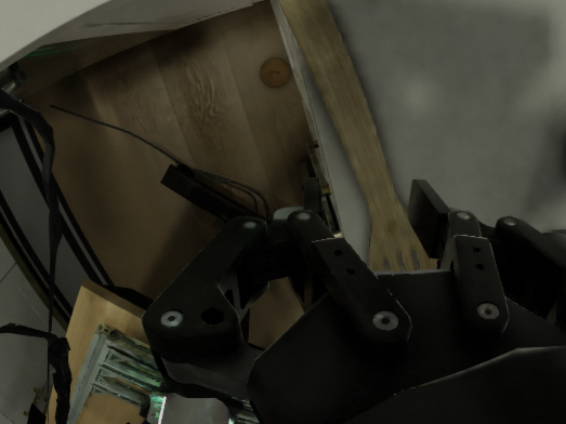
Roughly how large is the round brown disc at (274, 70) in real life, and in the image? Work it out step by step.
Real size ≈ 9.7 cm
Endpoints: (274, 57), (274, 87)
Size in pixels = 87 − 57 = 30 px
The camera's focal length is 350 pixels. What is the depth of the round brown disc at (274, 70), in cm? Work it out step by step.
Depth = focal length × real size / size in pixels = 350 × 9.7 / 30 = 113.2 cm
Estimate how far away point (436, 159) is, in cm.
25.8
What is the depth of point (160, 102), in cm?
109.8
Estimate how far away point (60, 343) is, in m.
0.091
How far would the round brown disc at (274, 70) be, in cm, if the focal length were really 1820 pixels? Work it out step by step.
Depth = focal length × real size / size in pixels = 1820 × 9.7 / 30 = 588.5 cm
